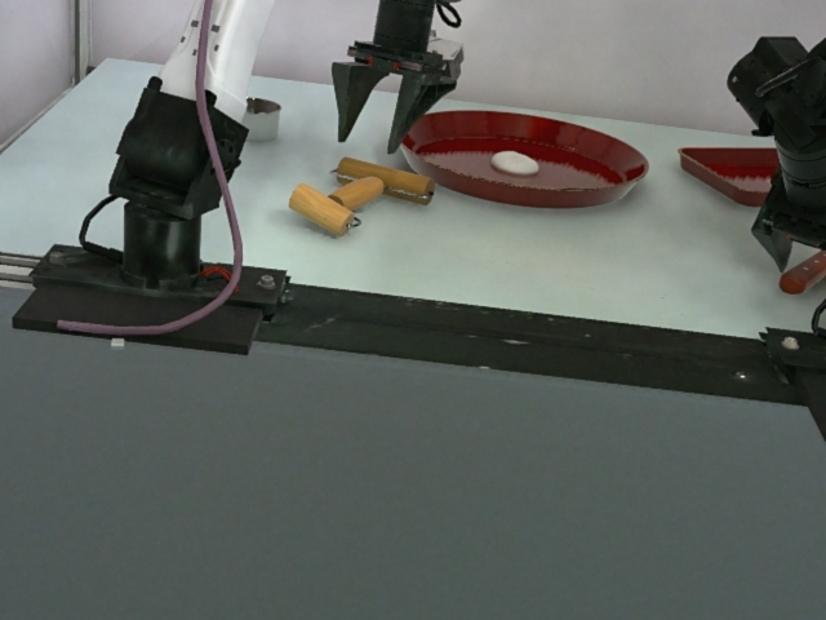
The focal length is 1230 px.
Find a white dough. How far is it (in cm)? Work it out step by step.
Pixel: (519, 164)
Edge pixels: (491, 157), (538, 169)
Size in the image = sqrt((538 - 491)^2 + (169 - 157)^2) = 49 px
Real size ≈ 5.8 cm
Depth = focal length * real size / size in the image = 1230 * 5.8 / 49 = 145.6 cm
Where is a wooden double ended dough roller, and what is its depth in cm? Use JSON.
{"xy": [407, 185], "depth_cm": 130.6}
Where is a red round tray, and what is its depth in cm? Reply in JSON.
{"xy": [582, 173], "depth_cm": 147.9}
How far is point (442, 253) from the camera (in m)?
1.20
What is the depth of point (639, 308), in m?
1.13
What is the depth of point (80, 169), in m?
1.30
